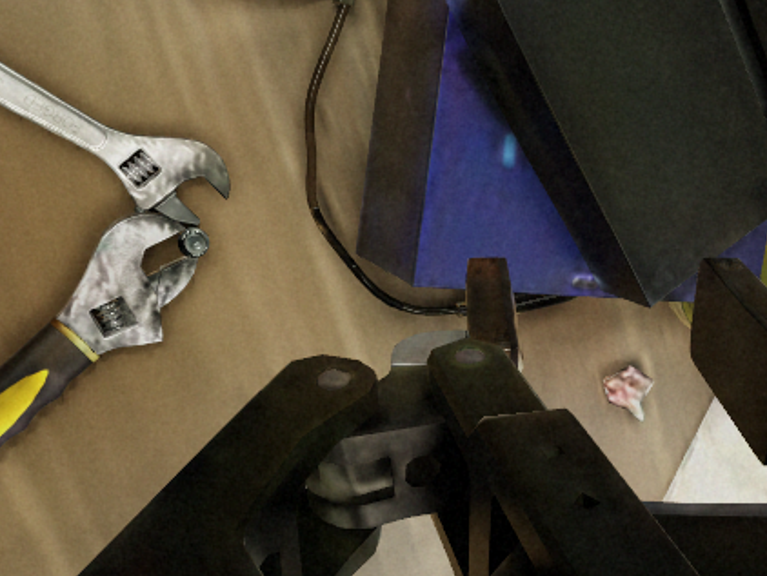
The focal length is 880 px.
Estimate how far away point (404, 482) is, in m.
0.119
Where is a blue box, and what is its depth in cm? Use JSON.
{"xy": [429, 226], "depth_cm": 37.5}
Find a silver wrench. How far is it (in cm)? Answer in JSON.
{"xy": [175, 157], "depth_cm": 39.9}
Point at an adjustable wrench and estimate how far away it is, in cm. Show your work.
Location: (142, 302)
Edge pixels: (12, 437), (181, 224)
Size in the image = sqrt((181 - 12)^2 + (437 - 224)^2) = 272 px
Physical size: about 11.9 cm
Distance from the camera = focal length * physical size / size in the image = 880 * 11.9 / 272 = 38.5 cm
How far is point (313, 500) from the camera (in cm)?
12.0
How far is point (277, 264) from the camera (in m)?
0.436
